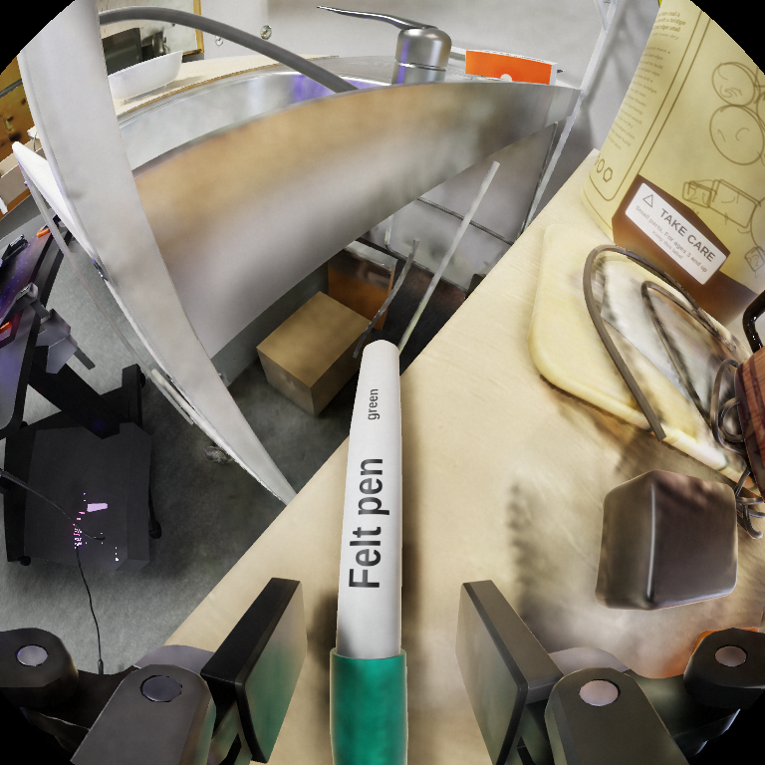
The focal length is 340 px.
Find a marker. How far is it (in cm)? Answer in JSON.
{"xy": [360, 556], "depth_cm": 6.9}
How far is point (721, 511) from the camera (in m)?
0.066
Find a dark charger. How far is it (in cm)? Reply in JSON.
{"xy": [665, 545], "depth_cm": 6.1}
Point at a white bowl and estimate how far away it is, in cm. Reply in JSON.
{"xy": [142, 83], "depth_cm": 33.4}
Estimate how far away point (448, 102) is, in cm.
16.7
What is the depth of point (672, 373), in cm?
11.5
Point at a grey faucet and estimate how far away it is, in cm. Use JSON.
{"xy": [243, 37], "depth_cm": 12.1}
